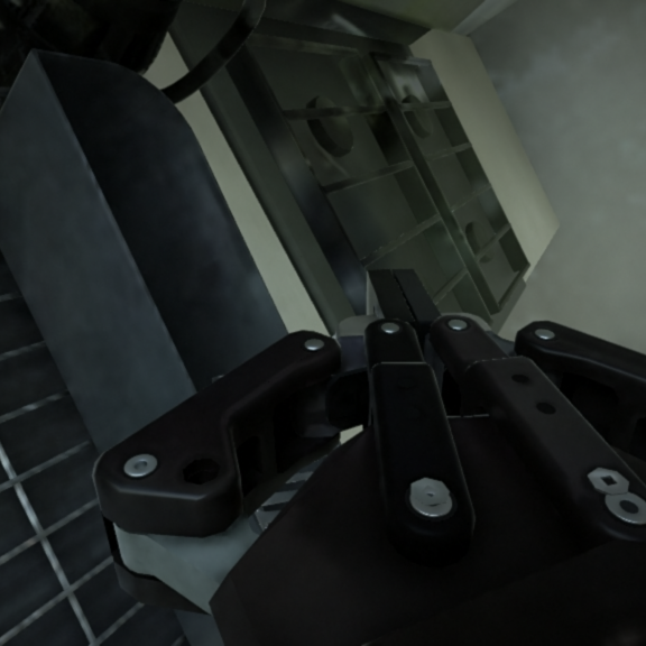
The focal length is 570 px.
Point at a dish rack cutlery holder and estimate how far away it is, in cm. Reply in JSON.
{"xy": [147, 199], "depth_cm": 33.7}
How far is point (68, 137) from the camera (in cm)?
24.9
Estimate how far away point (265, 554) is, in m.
0.077
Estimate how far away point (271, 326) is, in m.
0.321
